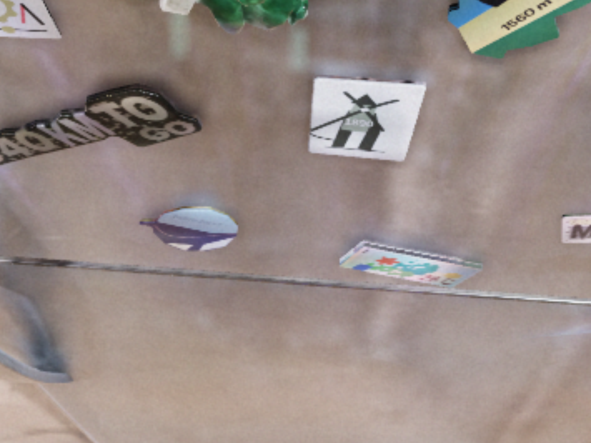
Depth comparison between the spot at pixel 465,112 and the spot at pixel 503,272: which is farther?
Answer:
the spot at pixel 503,272
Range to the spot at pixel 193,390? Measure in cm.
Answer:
120.3 cm
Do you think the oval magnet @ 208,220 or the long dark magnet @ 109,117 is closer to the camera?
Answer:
the long dark magnet
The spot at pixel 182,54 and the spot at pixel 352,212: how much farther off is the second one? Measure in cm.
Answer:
17.0 cm
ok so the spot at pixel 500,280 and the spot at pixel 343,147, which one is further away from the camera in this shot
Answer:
the spot at pixel 500,280
